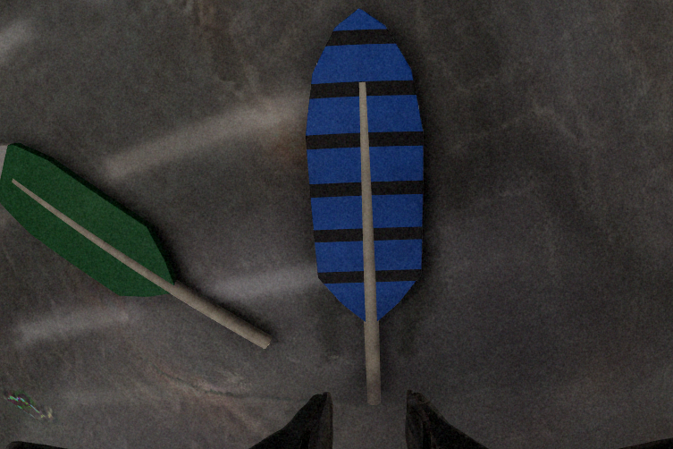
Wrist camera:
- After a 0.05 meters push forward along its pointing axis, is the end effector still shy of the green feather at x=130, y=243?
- No.
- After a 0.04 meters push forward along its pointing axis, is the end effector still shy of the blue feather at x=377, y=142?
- No.
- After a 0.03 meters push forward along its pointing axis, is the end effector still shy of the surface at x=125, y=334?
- No.
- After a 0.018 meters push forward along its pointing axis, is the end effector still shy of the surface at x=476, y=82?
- Yes.
